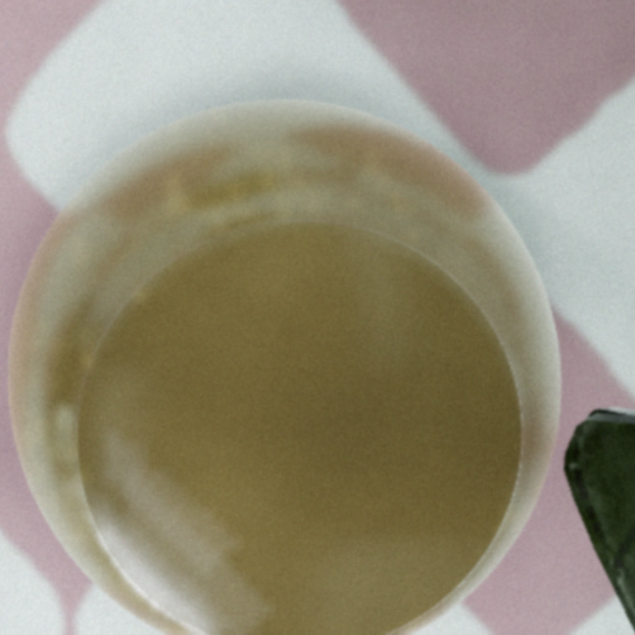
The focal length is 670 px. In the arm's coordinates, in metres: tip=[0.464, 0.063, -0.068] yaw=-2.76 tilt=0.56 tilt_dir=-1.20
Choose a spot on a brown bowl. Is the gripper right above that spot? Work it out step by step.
Brown bowl: at (272, 270)
Where the gripper would land: (274, 396)
Error right in the image ≈ 0.000 m
Error up in the image ≈ 0.018 m
Image right, in the arm's axes = (cos(yaw), sin(yaw)) = (cos(-2.76), sin(-2.76)) = (-0.928, -0.372)
Image up, in the arm's axes = (-sin(yaw), cos(yaw)) = (0.372, -0.928)
Move = error right · image right + error up · image up = 0.000 · (-0.928, -0.372) + 0.018 · (0.372, -0.928) = (0.007, -0.017) m
New position = tip + move = (0.464, 0.063) + (0.007, -0.017) = (0.471, 0.046) m
Distance to move = √(0.007² + (-0.017)²) = 0.018 m
Lined up (within 0.02 m)? 0.018 < 0.02, so yes
